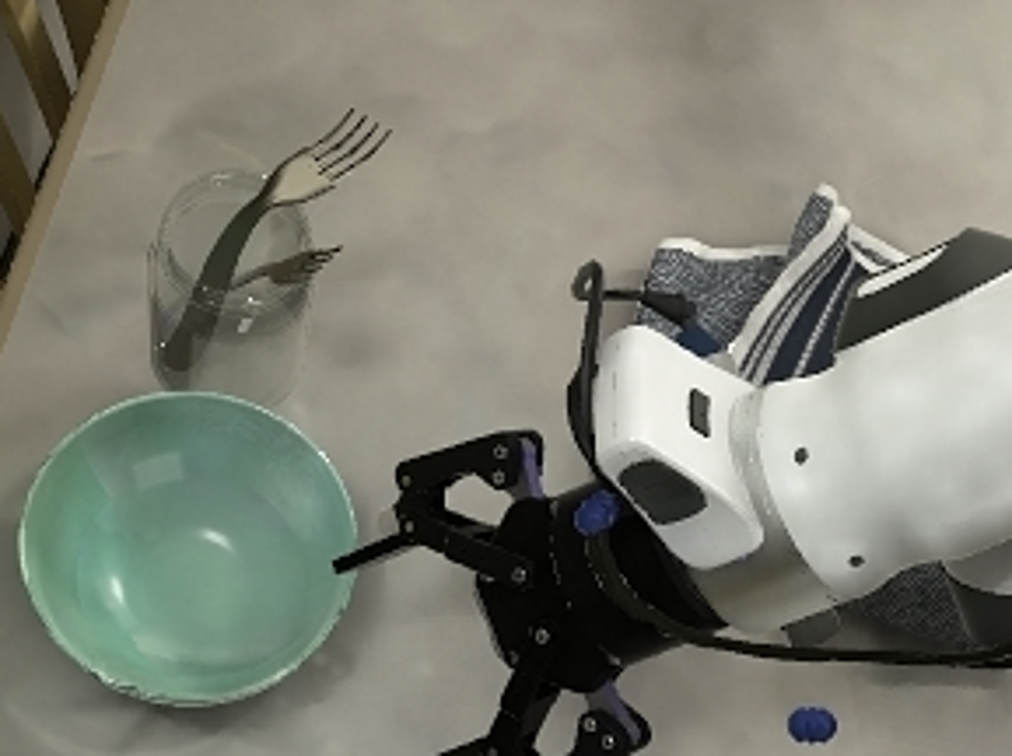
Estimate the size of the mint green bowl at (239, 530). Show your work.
True span: about 15.0 cm
Edges: (72, 430), (304, 662)
Span in the image = sqrt((304 - 72)^2 + (662 - 430)^2) = 328 px
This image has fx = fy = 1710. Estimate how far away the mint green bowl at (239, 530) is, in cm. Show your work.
Depth = focal length * true span / span in the image = 1710 * 15.0 / 328 = 78.2 cm
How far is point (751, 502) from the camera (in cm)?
61.7
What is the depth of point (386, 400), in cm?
90.8
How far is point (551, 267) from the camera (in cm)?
96.3
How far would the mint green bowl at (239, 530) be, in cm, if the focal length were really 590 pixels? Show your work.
Depth = focal length * true span / span in the image = 590 * 15.0 / 328 = 27.0 cm
